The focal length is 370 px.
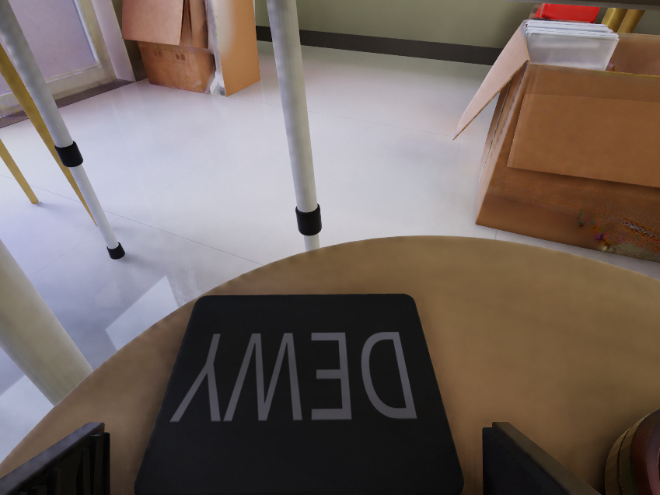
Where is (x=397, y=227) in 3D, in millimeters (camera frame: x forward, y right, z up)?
(850, 153, 46)

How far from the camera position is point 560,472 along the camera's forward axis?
2.72 inches

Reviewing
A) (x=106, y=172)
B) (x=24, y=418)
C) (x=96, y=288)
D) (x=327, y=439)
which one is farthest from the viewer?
(x=106, y=172)

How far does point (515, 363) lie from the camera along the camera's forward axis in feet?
0.411

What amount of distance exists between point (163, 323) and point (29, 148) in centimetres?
136.0

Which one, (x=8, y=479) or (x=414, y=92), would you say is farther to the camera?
(x=414, y=92)

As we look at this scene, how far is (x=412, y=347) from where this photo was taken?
111mm

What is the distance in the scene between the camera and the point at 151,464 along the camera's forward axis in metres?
0.085

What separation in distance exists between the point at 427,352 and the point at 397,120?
1.341 m

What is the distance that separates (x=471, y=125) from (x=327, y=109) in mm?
519

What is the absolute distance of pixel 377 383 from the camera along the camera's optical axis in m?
0.102

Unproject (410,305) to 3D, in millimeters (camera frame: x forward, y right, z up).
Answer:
(123, 26, -19)

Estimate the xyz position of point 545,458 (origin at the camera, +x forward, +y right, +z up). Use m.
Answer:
(0.074, 0.042, -0.041)

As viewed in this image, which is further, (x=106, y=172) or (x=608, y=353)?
(x=106, y=172)

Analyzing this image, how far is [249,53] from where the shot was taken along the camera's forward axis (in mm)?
1566

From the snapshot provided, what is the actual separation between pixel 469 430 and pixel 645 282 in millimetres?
113

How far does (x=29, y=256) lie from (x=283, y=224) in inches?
20.72

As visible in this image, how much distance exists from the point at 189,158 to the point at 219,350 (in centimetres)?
109.7

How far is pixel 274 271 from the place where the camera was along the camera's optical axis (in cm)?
16.1

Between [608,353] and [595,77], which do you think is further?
[595,77]

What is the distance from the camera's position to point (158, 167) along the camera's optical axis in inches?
41.42

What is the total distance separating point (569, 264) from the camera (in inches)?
6.58

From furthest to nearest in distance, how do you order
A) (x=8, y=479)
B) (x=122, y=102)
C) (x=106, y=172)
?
(x=122, y=102) → (x=106, y=172) → (x=8, y=479)
